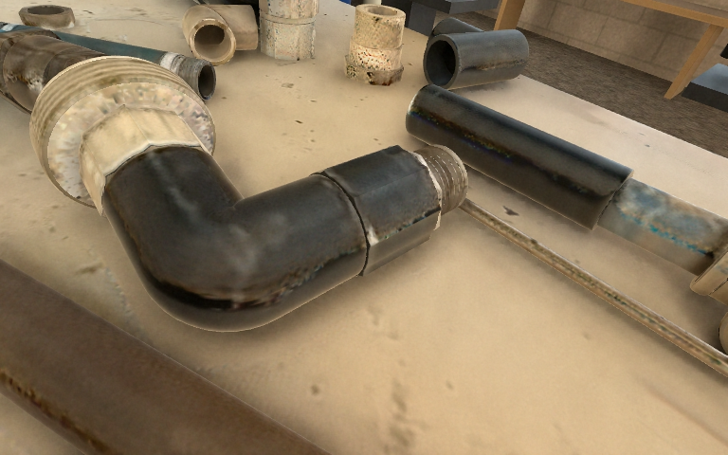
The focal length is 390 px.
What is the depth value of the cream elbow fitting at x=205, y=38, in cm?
26.7 centimetres
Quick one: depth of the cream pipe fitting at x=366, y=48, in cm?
24.3 centimetres
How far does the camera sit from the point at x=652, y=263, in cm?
15.3 centimetres
